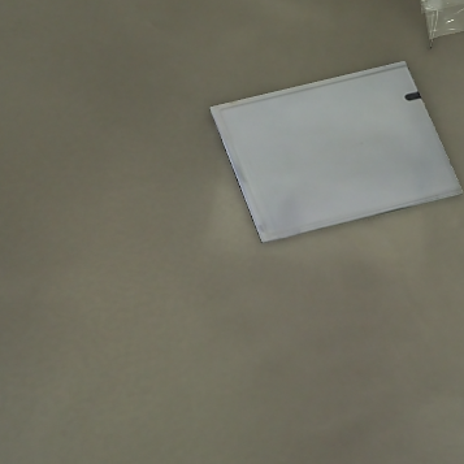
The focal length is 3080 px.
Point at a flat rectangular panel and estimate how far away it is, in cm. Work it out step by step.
Pixel: (386, 151)
Edge pixels: (235, 175), (433, 126)
Apparent span = √((433 - 235)² + (175 - 126)²) = 204 px
Real span ≈ 20.1 cm
Distance = focal length × real span / apparent span = 3080 × 20.1 / 204 = 303.5 cm
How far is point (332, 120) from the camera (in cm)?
298.4
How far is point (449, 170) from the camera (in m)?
2.949
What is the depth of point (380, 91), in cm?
300.6
